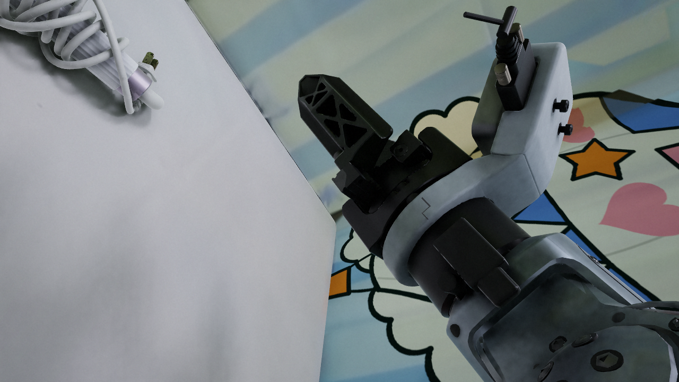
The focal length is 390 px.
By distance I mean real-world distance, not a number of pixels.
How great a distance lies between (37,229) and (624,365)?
280 mm

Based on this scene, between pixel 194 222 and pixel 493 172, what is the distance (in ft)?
0.92

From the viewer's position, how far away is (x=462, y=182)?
156 mm

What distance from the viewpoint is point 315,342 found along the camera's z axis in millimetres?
457

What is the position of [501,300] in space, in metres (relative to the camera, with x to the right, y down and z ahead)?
(0.052, 0.035, 0.124)

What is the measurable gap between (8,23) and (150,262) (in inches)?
7.11

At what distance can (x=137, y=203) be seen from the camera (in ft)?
0.99

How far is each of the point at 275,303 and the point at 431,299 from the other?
0.29 metres

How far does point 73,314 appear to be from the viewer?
0.23 m

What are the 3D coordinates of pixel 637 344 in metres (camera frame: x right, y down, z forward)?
(0.063, 0.032, 0.082)

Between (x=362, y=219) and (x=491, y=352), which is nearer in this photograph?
(x=491, y=352)

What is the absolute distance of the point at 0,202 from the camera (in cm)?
21.6

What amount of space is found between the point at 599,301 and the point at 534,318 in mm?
21

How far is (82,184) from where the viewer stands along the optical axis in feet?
0.88

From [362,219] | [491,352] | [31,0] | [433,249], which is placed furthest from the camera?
[31,0]

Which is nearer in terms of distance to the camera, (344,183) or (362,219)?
(344,183)

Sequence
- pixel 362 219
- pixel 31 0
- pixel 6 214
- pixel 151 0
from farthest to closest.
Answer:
pixel 151 0
pixel 31 0
pixel 6 214
pixel 362 219

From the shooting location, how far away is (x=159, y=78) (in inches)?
15.64

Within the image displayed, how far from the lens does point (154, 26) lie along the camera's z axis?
16.86 inches

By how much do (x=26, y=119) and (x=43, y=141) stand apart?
1.6cm

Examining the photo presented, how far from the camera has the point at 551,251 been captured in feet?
0.43

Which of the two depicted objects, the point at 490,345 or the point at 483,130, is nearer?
the point at 490,345

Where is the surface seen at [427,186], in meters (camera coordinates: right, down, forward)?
(0.037, -0.002, 0.165)
